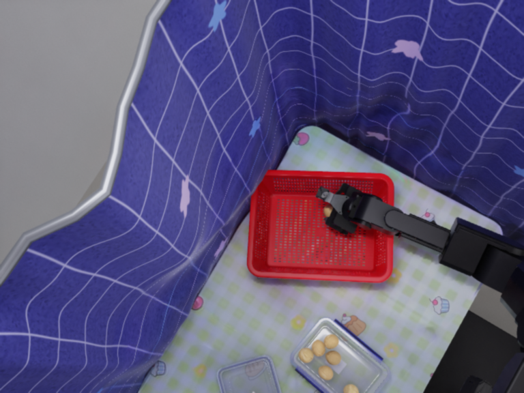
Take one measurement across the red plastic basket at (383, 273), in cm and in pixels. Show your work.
True size: about 26.9 cm
Edges: (319, 280), (322, 171)
Size in pixels = sqrt((322 - 319)^2 + (280 - 171)^2) = 109 px
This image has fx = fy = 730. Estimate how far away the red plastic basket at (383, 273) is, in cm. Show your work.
Distance from the camera = focal length * true size / size in pixels = 730 * 26.9 / 109 = 180.2 cm
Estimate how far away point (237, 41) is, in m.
1.19
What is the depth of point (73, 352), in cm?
112.2
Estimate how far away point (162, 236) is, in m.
1.14
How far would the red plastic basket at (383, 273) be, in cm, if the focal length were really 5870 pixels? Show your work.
Distance from the camera = focal length * true size / size in pixels = 5870 * 26.9 / 109 = 1448.7 cm
